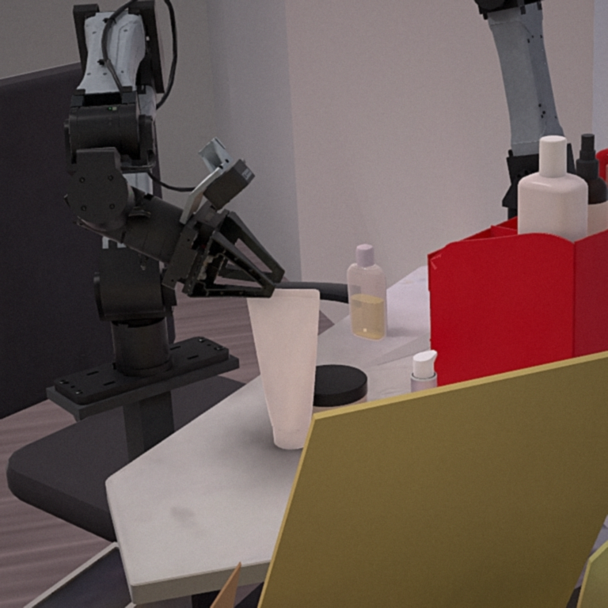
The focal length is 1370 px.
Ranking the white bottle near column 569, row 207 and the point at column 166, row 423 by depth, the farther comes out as the point at column 166, row 423.
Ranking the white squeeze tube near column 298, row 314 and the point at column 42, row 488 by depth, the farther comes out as the point at column 42, row 488.
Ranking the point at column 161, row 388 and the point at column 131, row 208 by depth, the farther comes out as the point at column 161, row 388.
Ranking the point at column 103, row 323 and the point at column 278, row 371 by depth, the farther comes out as the point at column 103, row 323.
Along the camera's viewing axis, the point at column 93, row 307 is 2.22 m out.
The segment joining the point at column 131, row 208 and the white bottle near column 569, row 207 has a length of 0.41 m.
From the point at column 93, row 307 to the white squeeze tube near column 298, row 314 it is 0.93 m.
